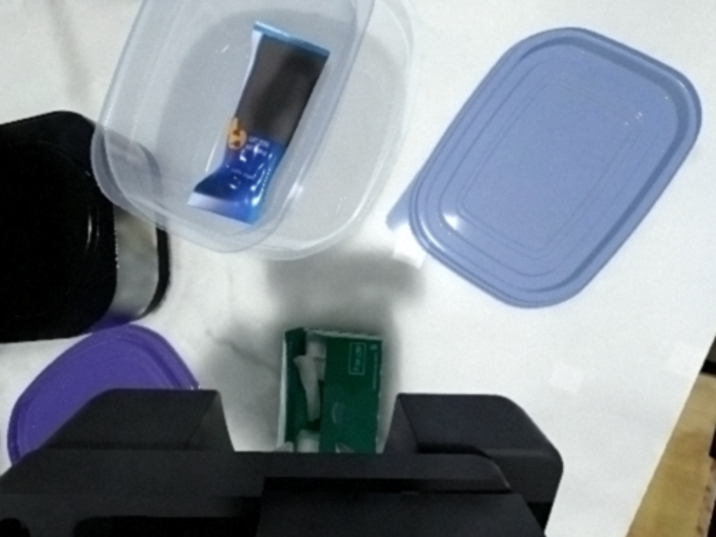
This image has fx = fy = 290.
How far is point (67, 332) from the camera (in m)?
0.173
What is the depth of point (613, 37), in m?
0.168
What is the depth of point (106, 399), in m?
0.043
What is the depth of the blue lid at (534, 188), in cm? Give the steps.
Physical size ≈ 15.8 cm
Endpoints: (470, 283), (631, 48)
Size in the image = √((631 - 470)² + (283 - 48)²) = 285 px
Distance from the camera = focal length × physical size / size in the image = 290 × 15.8 / 285 = 16.1 cm
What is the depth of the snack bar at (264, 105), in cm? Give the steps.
Physical size ≈ 12.5 cm
Endpoints: (220, 215), (293, 35)
Size in the image = √((293 - 220)² + (215 - 35)²) = 194 px
Distance from the camera = focal length × physical size / size in the image = 290 × 12.5 / 194 = 18.7 cm
